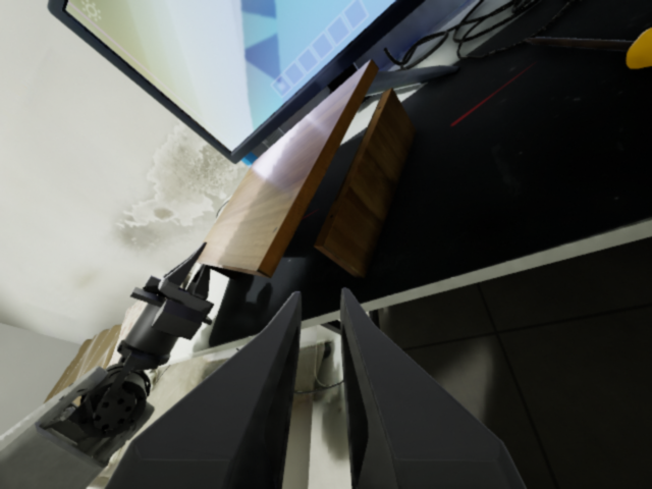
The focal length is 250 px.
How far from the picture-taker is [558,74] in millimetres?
230

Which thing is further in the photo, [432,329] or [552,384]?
[432,329]

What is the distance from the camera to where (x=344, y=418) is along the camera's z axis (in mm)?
954

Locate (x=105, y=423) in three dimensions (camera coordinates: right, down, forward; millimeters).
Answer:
(-244, 198, 281)

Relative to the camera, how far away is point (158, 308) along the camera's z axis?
32.5cm

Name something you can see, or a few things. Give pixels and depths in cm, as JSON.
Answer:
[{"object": "brown wooden box", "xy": [278, 195], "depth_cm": 21.4}, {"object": "brown wooden board", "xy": [359, 193], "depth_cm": 24.7}, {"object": "yellow screwdriver", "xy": [639, 50], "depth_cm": 17.6}]

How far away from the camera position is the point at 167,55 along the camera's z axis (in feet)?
1.30

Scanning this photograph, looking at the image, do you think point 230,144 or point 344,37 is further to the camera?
point 230,144

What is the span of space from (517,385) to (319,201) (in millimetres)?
762

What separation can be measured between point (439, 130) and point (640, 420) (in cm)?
78.2

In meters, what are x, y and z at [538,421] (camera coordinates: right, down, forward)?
(0.533, 0.443, 0.636)

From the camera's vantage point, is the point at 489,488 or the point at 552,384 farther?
the point at 552,384

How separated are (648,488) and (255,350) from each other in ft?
2.96

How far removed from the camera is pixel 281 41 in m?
0.37

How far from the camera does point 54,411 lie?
0.27 metres

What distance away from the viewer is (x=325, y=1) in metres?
0.34

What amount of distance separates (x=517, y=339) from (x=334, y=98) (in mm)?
856

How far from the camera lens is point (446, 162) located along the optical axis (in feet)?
0.87
